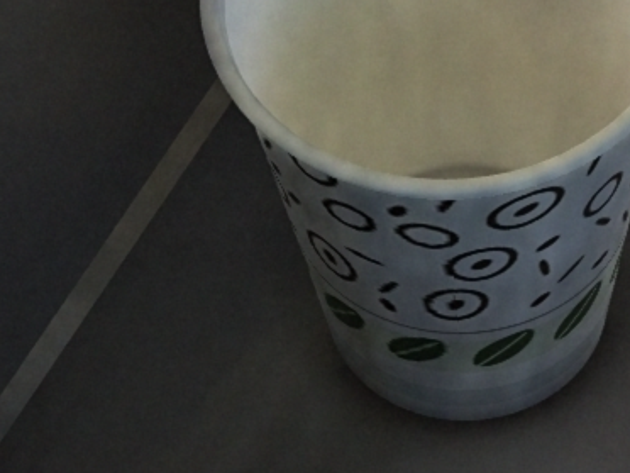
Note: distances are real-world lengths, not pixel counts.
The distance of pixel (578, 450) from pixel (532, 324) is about 44mm.
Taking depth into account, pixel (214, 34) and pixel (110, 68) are 75mm apart.
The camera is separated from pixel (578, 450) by 851mm.
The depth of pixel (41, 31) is 801mm.
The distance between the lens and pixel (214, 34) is 768mm.
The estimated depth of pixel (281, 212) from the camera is 883mm.
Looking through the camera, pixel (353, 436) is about 855mm away.
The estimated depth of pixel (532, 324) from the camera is 817mm.
